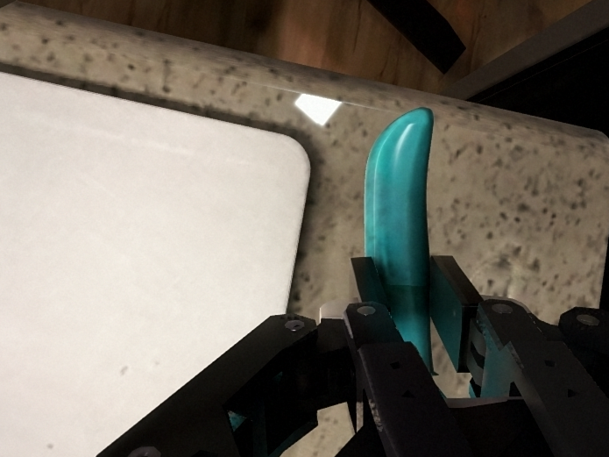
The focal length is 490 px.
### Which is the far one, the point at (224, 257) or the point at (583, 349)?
The point at (224, 257)

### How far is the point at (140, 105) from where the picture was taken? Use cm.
19.5 cm

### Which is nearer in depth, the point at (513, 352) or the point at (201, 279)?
The point at (513, 352)

